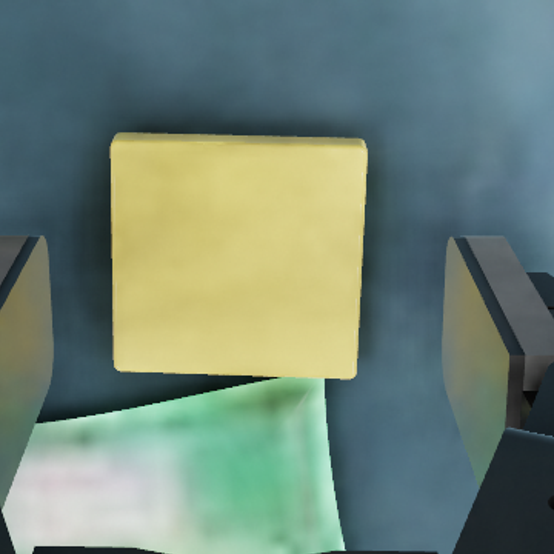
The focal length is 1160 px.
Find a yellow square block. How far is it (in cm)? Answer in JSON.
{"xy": [186, 299], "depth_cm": 16.6}
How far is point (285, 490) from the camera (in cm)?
17.4
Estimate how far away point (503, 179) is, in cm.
16.3
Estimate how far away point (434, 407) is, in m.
0.174
